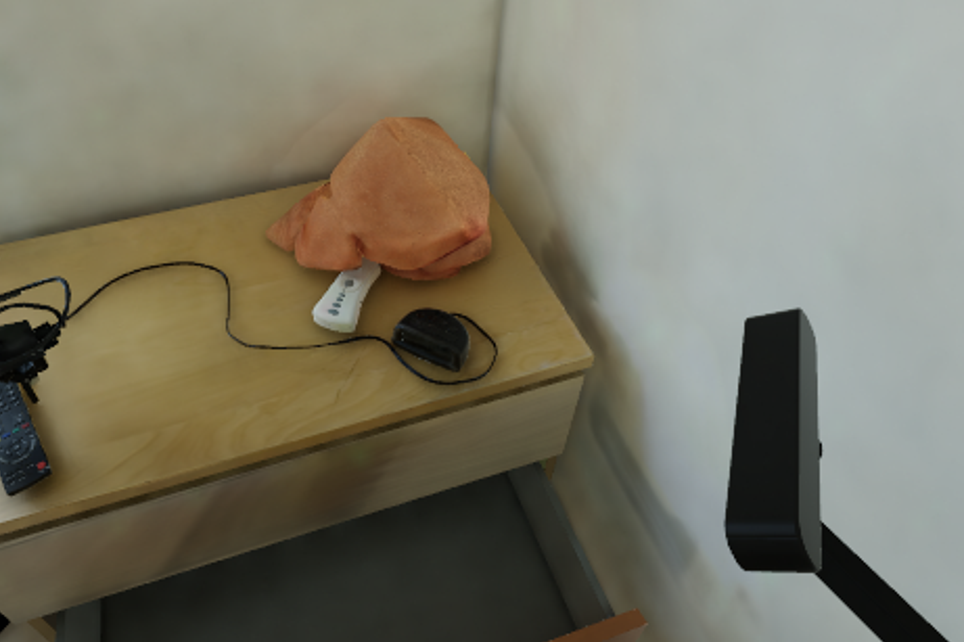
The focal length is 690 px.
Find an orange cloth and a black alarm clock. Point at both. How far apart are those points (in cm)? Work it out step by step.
Orange cloth: pixel (392, 201), depth ≈ 93.7 cm
Black alarm clock: pixel (450, 352), depth ≈ 88.2 cm
Offset in the image plane ≈ 20.9 cm
Depth offset = 93.7 - 88.2 = 5.5 cm
Total distance = √(offset in the image plane² + depth offset²) = √(20.9² + 5.5²) = 21.6 cm
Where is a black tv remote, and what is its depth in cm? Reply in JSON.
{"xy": [19, 448], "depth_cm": 79.3}
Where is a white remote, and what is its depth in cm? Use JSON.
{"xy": [339, 302], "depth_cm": 94.4}
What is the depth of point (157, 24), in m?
0.969
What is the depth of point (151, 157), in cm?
110.0
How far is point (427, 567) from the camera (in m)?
1.156
